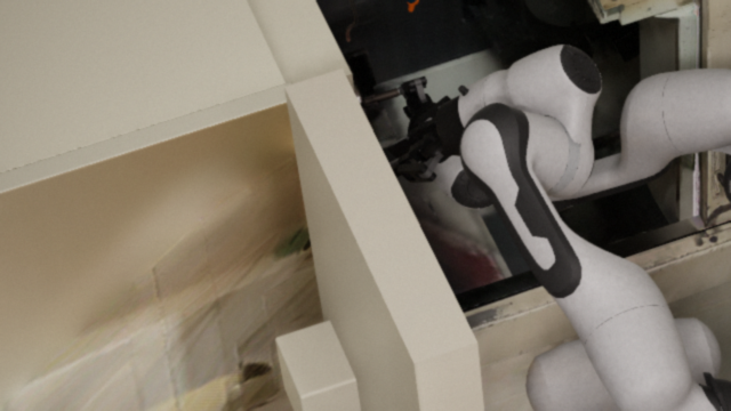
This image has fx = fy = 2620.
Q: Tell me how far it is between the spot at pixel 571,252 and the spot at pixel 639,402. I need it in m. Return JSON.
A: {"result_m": 0.19}
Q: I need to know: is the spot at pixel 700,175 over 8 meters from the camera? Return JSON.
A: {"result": false}
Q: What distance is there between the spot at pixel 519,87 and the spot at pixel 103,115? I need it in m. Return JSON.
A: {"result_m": 0.53}
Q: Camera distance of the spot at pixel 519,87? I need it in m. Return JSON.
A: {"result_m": 3.21}
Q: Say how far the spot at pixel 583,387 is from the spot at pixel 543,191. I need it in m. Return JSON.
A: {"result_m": 0.35}
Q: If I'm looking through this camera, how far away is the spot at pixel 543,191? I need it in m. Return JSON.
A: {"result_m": 3.10}
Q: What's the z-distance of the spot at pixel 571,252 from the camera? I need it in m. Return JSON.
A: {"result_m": 3.06}
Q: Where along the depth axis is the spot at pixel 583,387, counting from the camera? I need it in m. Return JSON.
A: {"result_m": 3.33}
